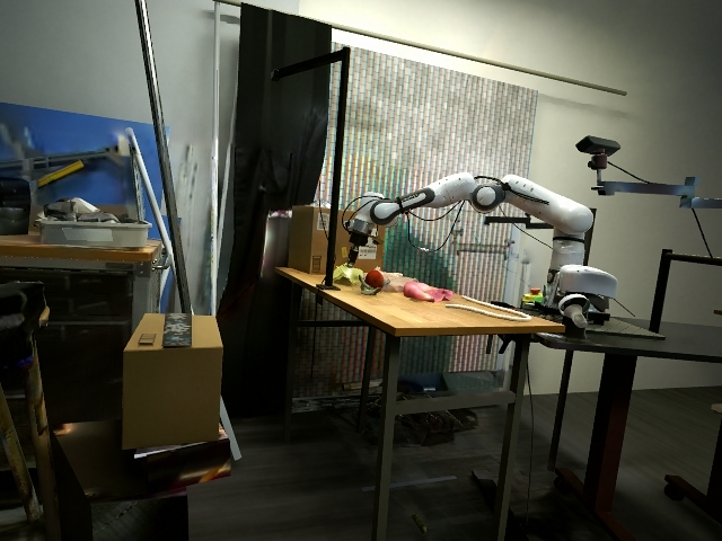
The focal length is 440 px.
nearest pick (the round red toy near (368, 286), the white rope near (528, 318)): The white rope
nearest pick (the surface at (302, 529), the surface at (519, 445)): The surface at (302, 529)
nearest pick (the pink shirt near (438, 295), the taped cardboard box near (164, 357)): The taped cardboard box
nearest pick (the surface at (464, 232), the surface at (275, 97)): The surface at (275, 97)
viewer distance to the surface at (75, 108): 2.09 m
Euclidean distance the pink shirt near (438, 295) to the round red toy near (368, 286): 0.26 m
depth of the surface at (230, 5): 2.26 m
